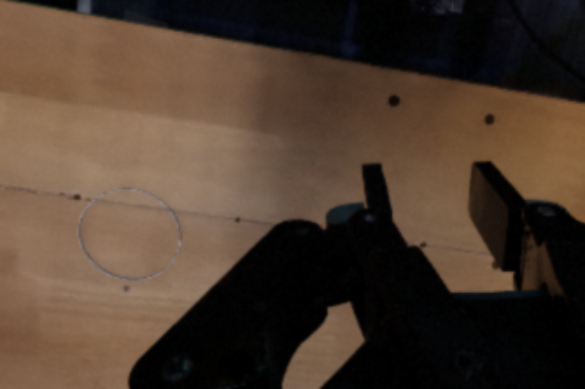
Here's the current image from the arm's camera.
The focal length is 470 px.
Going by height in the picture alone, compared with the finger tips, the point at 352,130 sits higher.
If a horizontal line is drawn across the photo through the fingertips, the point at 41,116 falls above it.
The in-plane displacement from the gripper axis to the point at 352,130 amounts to 0.7 in left and 1.8 in down.
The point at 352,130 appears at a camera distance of 15.0 in.
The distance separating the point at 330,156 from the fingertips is 8.5 in.
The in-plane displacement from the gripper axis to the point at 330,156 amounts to 1.4 in left and 2.6 in down.
